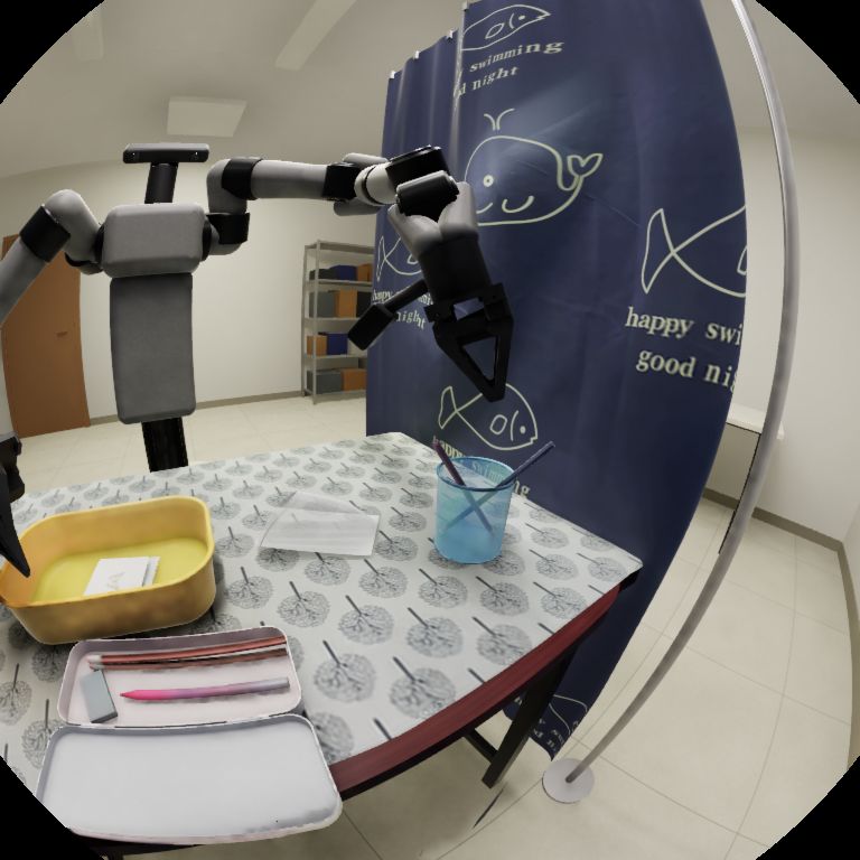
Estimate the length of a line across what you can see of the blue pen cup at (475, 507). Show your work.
Real span ~ 12.9 cm
Edges: (473, 564), (477, 457)
Apparent span = sqrt((477 - 473)**2 + (564 - 457)**2) = 107 px
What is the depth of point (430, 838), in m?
0.47
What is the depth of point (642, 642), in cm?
105.0
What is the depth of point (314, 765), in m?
0.15
